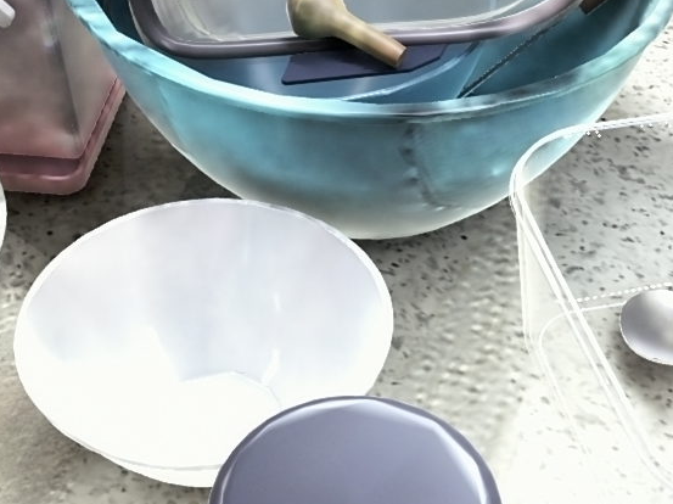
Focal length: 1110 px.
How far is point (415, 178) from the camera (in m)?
0.420
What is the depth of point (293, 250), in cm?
42.9
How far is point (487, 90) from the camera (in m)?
0.568
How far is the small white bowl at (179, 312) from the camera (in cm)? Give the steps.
Actual size ~ 12.9 cm
Opposite edges: (48, 419), (350, 240)
Size in pixels = sqrt((350 - 48)**2 + (419 - 240)**2) = 351 px
Distance = focal length * actual size / size in pixels = 1110 * 12.9 / 351 = 40.8 cm
